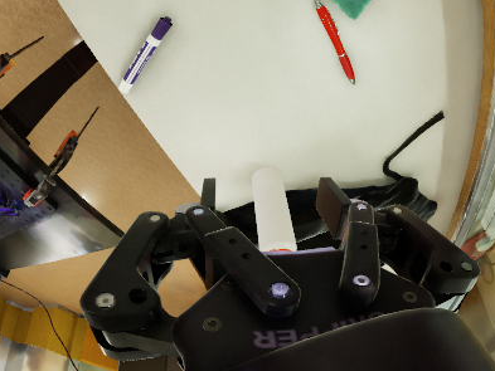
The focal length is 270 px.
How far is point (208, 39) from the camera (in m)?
0.325
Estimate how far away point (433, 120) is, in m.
0.385
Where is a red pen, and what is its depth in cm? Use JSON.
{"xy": [320, 9], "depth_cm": 28.5}
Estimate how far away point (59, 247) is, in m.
0.523
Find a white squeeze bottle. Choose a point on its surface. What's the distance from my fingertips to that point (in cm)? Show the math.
Where the fingertips would meet: at (266, 188), depth ≈ 16.8 cm
White squeeze bottle: at (272, 219), depth ≈ 36.9 cm
Forward = object depth - fingertip depth = 36.9 - 16.8 = 20.1 cm
Right of the fingertips ≈ 4.5 cm
Down from the fingertips ≈ 7.3 cm
Straight-line distance = √(forward² + right² + down²) = √(20.1² + 4.5² + 7.3²) = 21.9 cm
